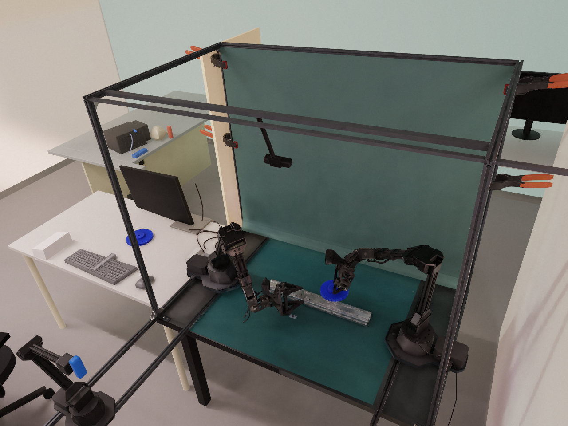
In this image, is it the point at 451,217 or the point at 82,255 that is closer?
the point at 451,217

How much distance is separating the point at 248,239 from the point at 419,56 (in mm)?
1301

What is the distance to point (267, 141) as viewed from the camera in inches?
49.41

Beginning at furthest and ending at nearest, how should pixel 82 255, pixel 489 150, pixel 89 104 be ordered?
pixel 82 255 > pixel 89 104 > pixel 489 150

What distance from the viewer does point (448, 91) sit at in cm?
154.8

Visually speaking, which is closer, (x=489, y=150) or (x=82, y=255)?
(x=489, y=150)

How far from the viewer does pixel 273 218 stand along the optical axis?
2305mm

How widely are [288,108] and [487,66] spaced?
0.80 meters

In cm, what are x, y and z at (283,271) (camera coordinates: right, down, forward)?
(-0.1, 29.3, 214.9)

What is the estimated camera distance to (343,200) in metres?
2.02

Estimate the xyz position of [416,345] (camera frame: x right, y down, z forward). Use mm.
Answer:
(499, 497, 1617)

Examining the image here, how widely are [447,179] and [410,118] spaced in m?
0.29

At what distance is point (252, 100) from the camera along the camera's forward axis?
1.97 meters

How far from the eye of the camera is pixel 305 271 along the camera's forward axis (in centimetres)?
214.2

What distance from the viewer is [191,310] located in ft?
6.46

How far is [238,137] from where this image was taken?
2130mm

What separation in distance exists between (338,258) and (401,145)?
34.73 inches
